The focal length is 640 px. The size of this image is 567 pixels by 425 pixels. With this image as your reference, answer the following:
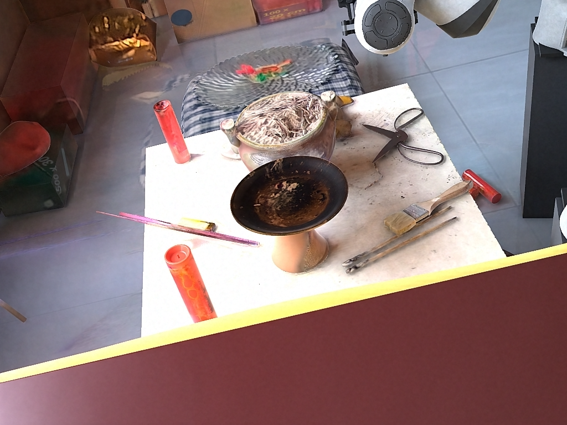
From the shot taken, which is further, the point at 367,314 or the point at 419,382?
the point at 367,314

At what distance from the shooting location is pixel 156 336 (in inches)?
23.04

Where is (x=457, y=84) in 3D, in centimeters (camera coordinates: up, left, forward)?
(46.3, -62.6, 231.9)

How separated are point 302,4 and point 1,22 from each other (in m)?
1.302

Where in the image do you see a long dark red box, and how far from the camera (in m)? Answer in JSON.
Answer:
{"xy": [52, 69], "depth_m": 2.533}

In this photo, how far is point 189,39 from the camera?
9.859ft

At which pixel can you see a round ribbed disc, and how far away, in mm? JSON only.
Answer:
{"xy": [246, 88], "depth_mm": 2101}

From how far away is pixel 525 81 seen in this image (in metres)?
2.252

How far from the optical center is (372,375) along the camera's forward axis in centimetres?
50.5

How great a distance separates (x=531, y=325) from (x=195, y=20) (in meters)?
2.691

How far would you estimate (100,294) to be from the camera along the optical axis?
1862 mm

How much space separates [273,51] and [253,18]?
76.2 centimetres

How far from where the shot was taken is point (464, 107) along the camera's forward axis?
2204 millimetres

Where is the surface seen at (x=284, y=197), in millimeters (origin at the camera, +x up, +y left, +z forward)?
(25, -1, 1045)

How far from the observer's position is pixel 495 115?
7.014 ft

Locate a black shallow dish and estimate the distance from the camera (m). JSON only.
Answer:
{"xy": [262, 201], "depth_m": 1.047}

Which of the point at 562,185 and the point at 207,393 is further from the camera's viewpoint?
the point at 562,185

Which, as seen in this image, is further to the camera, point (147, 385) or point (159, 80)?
point (159, 80)

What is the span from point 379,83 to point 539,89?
986mm

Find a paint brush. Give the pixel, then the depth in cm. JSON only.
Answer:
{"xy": [404, 219], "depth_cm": 110.8}

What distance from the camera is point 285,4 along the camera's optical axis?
9.704 feet
